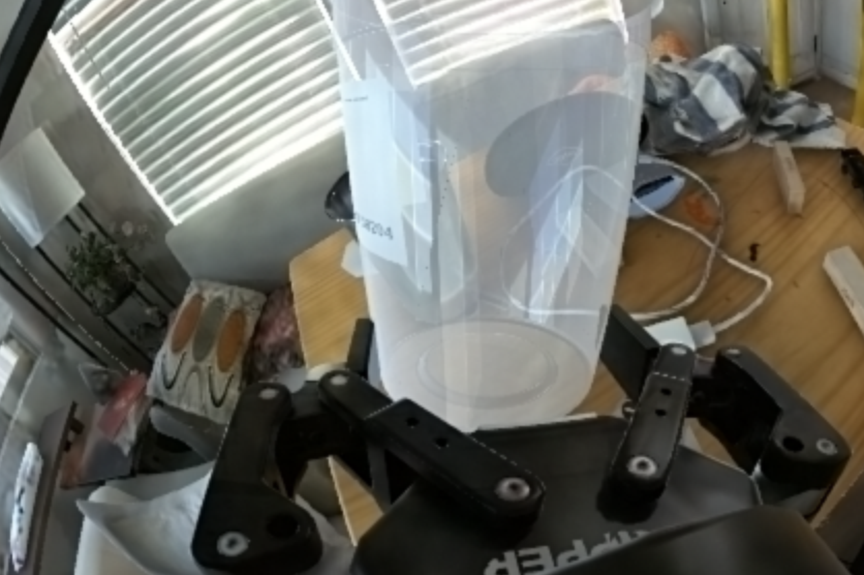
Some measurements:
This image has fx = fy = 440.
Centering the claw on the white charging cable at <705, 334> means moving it 14.7 centimeters right and 4.0 centimeters down.
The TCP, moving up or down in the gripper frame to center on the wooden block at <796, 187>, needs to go 4.6 centimeters up.
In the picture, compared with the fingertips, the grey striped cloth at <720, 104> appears higher.
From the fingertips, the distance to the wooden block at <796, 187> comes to 29.4 centimeters.
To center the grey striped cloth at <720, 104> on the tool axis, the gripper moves 24.6 centimeters right and 10.7 centimeters up.
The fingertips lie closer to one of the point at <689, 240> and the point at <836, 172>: the point at <689, 240>.
